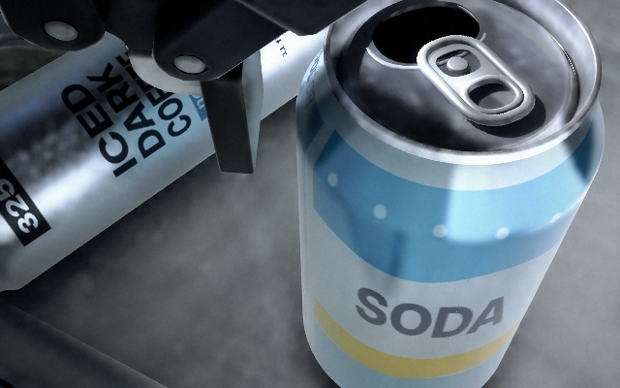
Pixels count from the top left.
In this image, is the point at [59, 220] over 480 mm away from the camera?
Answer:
no
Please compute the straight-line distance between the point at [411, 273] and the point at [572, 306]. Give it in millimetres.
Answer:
119 mm
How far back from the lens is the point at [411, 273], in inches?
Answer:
6.0 in
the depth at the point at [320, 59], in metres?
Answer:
0.155 m
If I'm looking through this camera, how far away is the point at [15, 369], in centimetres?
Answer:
17.6 cm
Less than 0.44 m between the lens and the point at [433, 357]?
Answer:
yes
